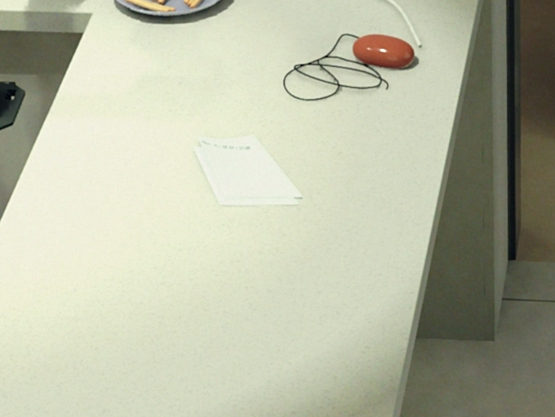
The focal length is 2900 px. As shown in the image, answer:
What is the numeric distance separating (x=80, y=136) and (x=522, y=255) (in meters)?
1.419

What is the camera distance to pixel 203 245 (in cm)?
400.5

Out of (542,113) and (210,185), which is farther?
(542,113)

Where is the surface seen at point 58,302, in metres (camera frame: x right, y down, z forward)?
(-0.294, 0.126, 3.900)

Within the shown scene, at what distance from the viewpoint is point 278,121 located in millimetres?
4291

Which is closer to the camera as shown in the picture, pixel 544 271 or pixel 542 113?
pixel 544 271

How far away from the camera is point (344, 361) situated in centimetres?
374.7

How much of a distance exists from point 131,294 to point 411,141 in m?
0.547

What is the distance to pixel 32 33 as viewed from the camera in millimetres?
4681

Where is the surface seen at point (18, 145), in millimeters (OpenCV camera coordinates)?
(-428, -103, 4797)

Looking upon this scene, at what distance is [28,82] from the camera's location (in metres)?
4.731

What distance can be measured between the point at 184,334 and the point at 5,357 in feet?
0.774

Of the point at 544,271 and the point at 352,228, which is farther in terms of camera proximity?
the point at 544,271

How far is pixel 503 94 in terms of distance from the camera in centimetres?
520.8

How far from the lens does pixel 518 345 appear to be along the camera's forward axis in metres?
5.212

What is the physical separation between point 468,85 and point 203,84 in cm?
71.3

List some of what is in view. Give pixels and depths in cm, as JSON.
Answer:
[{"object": "red mouse", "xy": [371, 48], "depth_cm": 441.1}, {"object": "folded papers", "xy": [232, 179], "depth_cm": 414.4}]

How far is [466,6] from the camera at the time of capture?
4.577 meters
